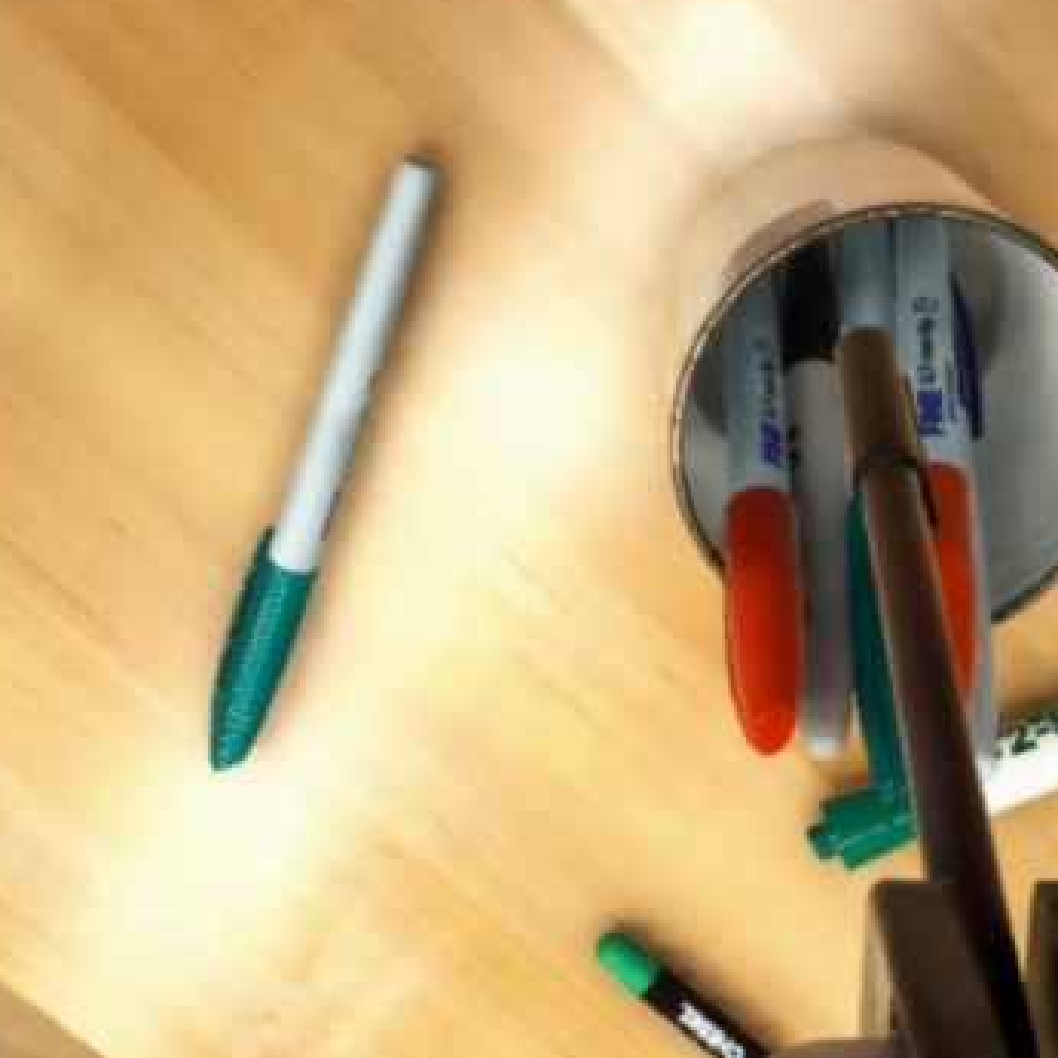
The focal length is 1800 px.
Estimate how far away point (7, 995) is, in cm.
81.4
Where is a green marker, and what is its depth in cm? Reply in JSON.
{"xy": [689, 1019], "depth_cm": 43.9}
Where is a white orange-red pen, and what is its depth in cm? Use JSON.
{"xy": [756, 417], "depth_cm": 31.2}
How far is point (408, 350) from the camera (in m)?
0.38
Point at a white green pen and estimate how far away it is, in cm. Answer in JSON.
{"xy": [344, 371], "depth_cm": 37.0}
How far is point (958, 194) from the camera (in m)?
0.30
